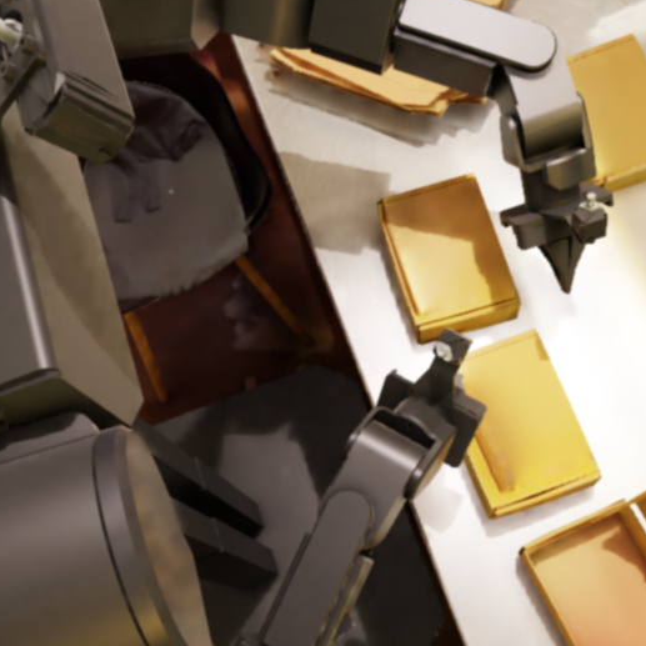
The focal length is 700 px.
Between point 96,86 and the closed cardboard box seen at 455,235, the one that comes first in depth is point 96,86.
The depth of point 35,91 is 30.8 cm.
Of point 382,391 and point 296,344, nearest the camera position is point 382,391.
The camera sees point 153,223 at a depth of 132.4 cm.
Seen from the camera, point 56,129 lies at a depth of 30.5 cm.
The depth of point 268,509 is 130.1 cm.
